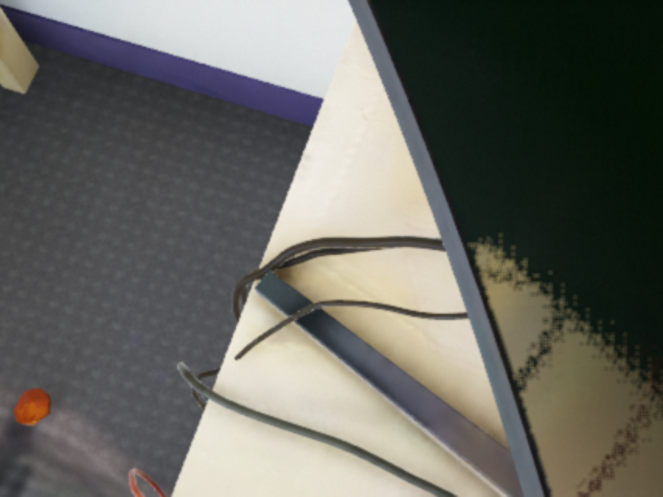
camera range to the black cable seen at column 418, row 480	39 centimetres
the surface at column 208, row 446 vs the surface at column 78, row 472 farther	the surface at column 78, row 472
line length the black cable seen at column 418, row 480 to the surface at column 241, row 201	93 centimetres
